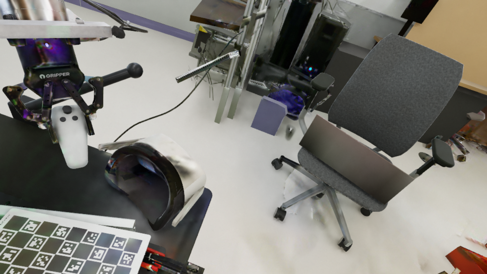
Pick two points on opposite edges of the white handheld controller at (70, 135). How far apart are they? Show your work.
Physical size ≈ 11.5 cm
Edges: (65, 105), (77, 168)
Size in the image = √((77 − 65)² + (168 − 105)²) = 64 px
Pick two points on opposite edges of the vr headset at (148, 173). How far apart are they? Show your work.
Physical size ≈ 14.0 cm
Edges: (126, 195), (179, 145)
Size in the image = √((179 − 126)² + (195 − 145)²) = 73 px
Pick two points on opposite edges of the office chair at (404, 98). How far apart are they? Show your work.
Physical size ≈ 46.2 cm
Edges: (358, 67), (435, 119)
Size in the image = √((435 − 358)² + (119 − 67)²) = 93 px
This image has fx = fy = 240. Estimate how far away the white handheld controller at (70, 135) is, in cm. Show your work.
Distance from the camera = focal length × physical size ÷ size in the image = 240 × 11.5 ÷ 64 = 43.1 cm
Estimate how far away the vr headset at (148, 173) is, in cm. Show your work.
Distance from the camera = focal length × physical size ÷ size in the image = 240 × 14.0 ÷ 73 = 46.0 cm
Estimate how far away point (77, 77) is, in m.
0.427
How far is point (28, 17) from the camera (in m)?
0.354
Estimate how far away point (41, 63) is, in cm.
37.6
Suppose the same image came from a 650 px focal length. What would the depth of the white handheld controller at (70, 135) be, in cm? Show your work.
Distance from the camera = focal length × physical size ÷ size in the image = 650 × 11.5 ÷ 64 = 116.8 cm
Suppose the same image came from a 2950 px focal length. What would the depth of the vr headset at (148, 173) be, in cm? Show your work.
Distance from the camera = focal length × physical size ÷ size in the image = 2950 × 14.0 ÷ 73 = 565.8 cm
